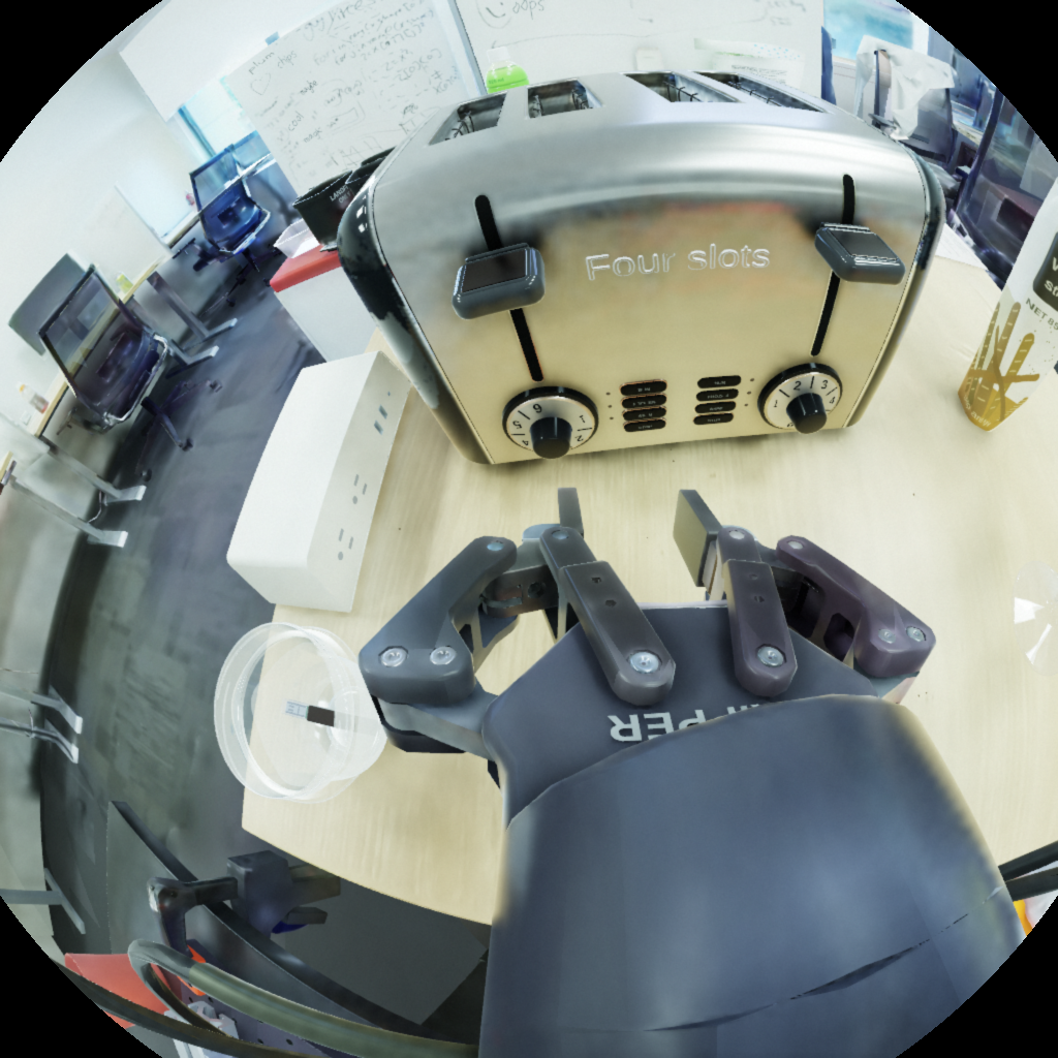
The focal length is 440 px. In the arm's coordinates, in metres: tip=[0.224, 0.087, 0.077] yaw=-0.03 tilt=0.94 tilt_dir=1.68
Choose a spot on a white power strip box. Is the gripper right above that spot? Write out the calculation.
White power strip box: pixel (330, 426)
Going straight down, the gripper lands at: (630, 571)
Offset right in the picture: about -0.180 m
Offset up in the picture: about 0.089 m
Picture right, in the arm's axes = (cos(yaw), sin(yaw)) = (cos(-0.03), sin(-0.03)) = (1.000, -0.030)
Picture up, in the arm's axes = (-sin(yaw), cos(yaw)) = (0.030, 1.000)
Move = offset right * picture right + offset up * picture up = -0.180 * (1.000, -0.030) + 0.089 * (0.030, 1.000) = (-0.177, 0.094) m
Target = tip + move = (0.224, 0.087) + (-0.177, 0.094) = (0.047, 0.181) m
Length of the move = sqrt((-0.177)^2 + 0.094^2) = 0.200 m
Lined up (within 0.02 m)? 0.200 >= 0.02, so no
